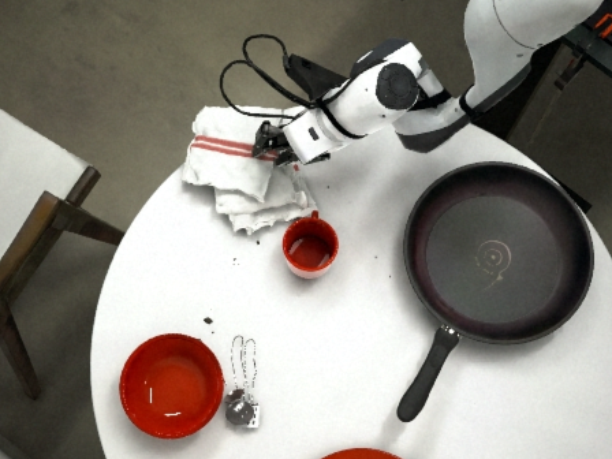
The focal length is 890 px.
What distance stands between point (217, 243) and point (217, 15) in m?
1.136

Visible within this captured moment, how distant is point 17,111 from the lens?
2382 mm

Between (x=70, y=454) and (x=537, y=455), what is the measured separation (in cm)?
118.3

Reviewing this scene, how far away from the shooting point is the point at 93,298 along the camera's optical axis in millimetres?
2242

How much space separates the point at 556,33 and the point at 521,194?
0.479 meters

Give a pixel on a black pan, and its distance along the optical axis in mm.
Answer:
(485,239), 1534 mm

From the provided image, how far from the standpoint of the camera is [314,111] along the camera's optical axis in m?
1.341

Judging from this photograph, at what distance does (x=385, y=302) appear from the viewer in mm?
1508

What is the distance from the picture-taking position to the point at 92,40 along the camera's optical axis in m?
2.447

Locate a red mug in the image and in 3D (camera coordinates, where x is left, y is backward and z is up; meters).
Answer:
[313, 235], at (-0.013, -1.536, -0.011)

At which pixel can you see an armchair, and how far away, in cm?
(8, 205), 189.4 cm

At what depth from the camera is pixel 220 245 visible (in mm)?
1530

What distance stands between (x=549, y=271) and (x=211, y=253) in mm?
577

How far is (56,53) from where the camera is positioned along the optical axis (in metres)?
2.433

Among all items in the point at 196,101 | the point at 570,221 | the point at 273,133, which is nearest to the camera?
the point at 273,133

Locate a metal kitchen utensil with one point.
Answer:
(247, 418)

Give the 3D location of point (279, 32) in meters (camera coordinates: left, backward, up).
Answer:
(0.074, -2.466, 0.549)

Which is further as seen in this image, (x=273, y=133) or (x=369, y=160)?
(x=369, y=160)

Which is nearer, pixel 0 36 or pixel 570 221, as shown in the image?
pixel 570 221

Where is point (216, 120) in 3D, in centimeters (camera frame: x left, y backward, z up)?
(15.8, -155.9, 19.1)

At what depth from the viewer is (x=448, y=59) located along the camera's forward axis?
2.453 metres

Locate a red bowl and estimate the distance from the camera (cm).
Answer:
[159, 373], 145.9 cm
